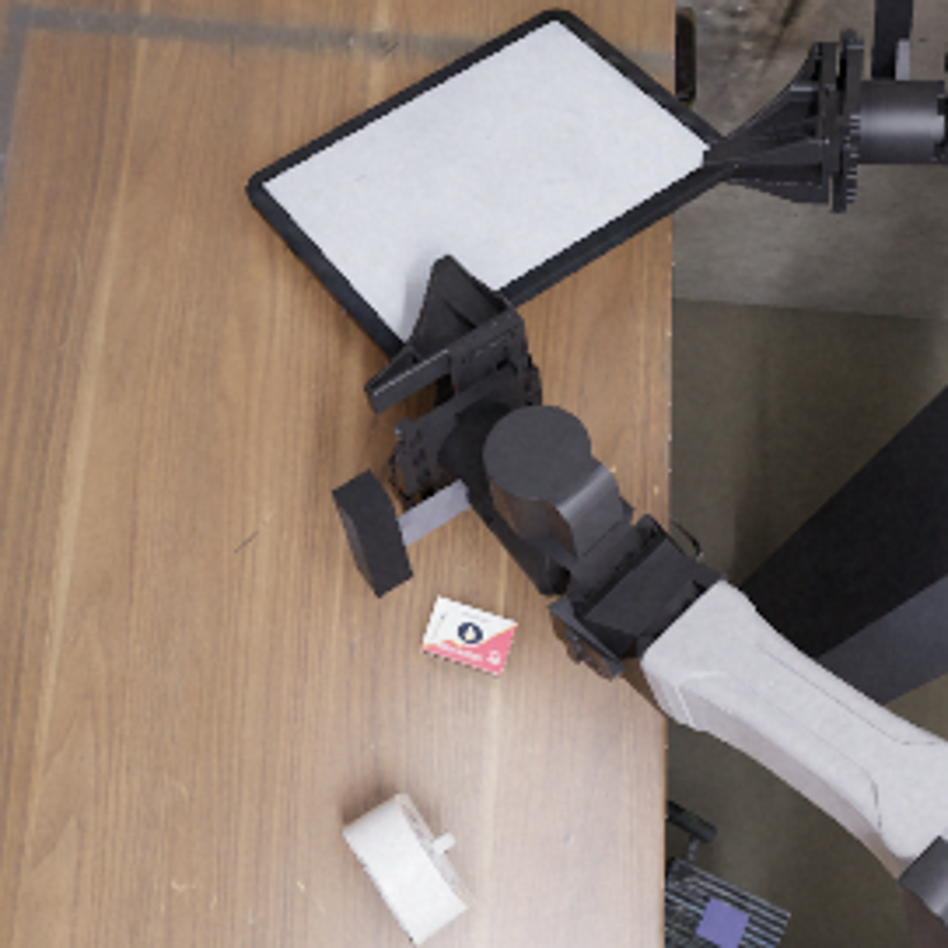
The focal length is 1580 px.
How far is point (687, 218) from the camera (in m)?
1.868
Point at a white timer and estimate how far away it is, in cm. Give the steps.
Position in the image: (407, 869)
Edge pixels: (378, 804), (450, 919)
Size in the image = sqrt((450 - 378)^2 + (919 - 804)^2) = 136 px
Real size: about 7.7 cm
Depth = focal length * real size / size in the image = 1580 * 7.7 / 136 = 89.5 cm
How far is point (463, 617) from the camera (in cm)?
101.7
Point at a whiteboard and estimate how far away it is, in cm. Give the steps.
Position in the image: (540, 96)
Edge pixels: (315, 279), (660, 86)
Size in the image = sqrt((660 - 315)^2 + (279 - 86)^2) = 395 px
Real size: about 28.0 cm
Depth = focal length * real size / size in the image = 1580 * 28.0 / 395 = 112.0 cm
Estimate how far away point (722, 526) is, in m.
1.974
